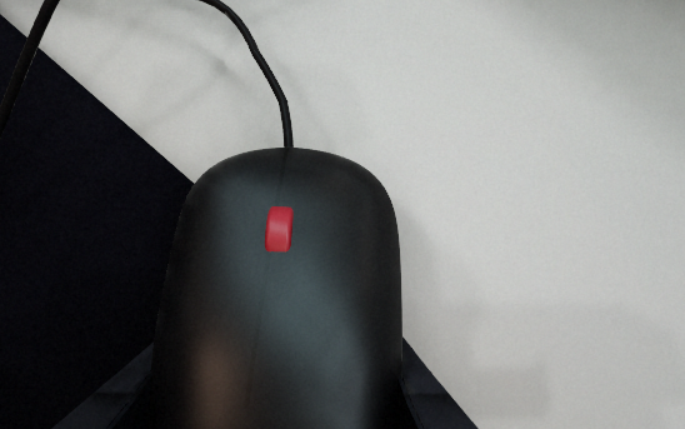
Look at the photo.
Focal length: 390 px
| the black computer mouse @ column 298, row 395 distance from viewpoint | 7.3 centimetres. |
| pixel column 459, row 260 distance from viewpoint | 13.0 centimetres. |
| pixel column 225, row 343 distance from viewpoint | 7.6 centimetres. |
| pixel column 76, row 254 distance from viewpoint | 12.3 centimetres. |
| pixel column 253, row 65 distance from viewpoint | 14.0 centimetres. |
